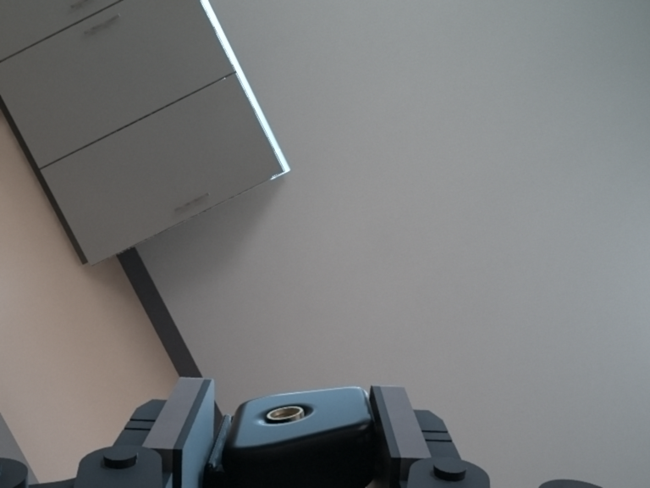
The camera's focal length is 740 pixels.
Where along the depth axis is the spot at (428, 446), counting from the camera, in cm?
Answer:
13.3cm
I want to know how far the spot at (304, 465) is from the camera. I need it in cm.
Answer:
13.4cm
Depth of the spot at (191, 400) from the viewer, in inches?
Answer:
5.5in
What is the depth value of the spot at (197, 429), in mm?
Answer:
134mm
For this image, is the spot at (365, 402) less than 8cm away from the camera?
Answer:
no
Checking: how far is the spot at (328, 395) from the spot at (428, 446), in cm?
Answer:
3.2cm
